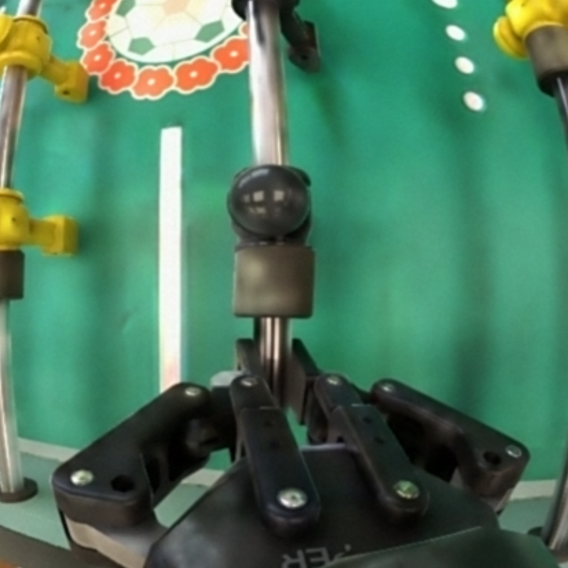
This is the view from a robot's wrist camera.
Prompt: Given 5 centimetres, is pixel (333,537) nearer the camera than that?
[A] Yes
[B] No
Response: [B]

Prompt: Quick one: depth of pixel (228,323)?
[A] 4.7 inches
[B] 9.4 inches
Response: [B]

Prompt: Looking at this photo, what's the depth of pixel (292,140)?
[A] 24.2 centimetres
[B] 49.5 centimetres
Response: [A]

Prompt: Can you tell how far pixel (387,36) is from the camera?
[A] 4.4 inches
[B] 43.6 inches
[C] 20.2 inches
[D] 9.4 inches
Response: [D]

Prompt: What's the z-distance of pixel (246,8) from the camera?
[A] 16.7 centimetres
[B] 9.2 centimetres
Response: [A]

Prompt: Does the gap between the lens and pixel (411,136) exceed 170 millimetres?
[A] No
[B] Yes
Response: [B]

